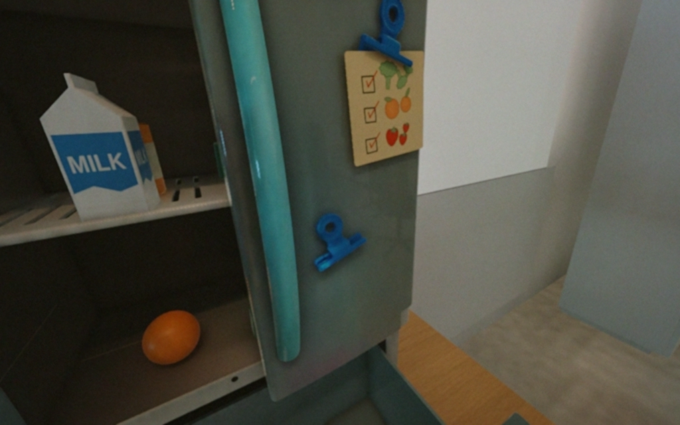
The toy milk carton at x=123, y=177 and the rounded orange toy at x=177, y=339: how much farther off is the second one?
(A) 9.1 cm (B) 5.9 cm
(B)
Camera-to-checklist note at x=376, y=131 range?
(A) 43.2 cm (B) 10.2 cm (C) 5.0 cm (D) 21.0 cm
(D)
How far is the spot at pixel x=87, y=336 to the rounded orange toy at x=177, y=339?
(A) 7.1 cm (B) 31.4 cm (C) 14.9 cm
(C)
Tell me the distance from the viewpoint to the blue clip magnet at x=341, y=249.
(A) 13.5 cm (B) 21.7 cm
(B)
